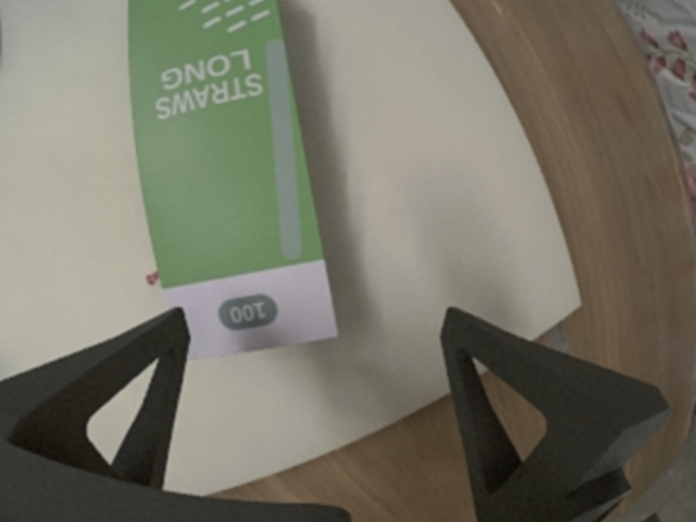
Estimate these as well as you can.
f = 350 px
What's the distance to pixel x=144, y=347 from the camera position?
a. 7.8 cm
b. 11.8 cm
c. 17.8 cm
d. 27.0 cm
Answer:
a.
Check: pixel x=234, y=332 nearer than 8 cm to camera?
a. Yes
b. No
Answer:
b.
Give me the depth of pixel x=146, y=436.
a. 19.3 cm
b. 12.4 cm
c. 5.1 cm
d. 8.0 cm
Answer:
d.
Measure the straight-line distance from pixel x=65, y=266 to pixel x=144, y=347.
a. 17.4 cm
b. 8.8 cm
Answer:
a.
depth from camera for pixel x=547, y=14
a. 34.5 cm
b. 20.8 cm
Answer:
b.
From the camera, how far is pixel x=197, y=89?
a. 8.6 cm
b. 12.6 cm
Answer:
b.
